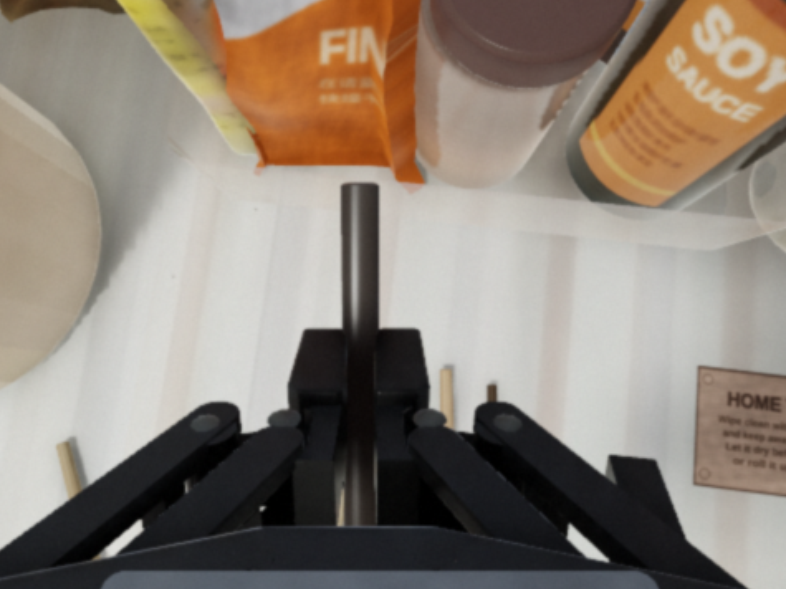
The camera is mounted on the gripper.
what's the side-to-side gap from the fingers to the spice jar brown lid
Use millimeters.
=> 40 mm to the right, approximately.
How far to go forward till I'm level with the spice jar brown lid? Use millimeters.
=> Roughly 80 mm.
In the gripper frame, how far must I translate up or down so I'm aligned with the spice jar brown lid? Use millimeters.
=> I'd say 55 mm up.
